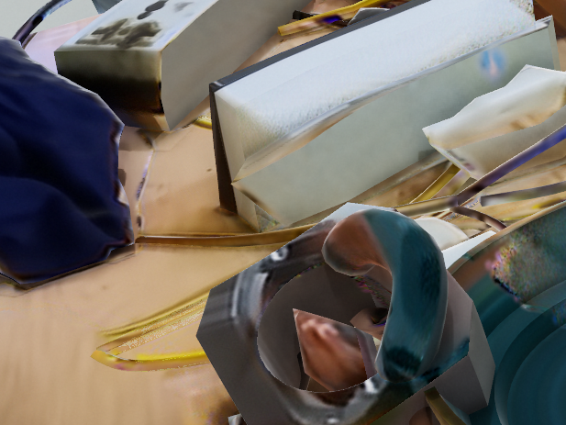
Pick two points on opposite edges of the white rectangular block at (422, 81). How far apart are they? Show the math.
Real size ~ 12.0 cm
Endpoints: (215, 166), (554, 28)
Apparent size = sqrt((554 - 215)**2 + (166 - 28)**2) = 366 px
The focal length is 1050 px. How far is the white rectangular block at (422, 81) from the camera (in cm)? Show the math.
Distance = focal length * real size / apparent size = 1050 * 12.0 / 366 = 34.4 cm
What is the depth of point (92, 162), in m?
0.36
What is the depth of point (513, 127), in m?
0.32
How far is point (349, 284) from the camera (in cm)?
25.3
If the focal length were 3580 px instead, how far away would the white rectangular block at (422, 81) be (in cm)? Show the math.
Distance = focal length * real size / apparent size = 3580 * 12.0 / 366 = 117.4 cm
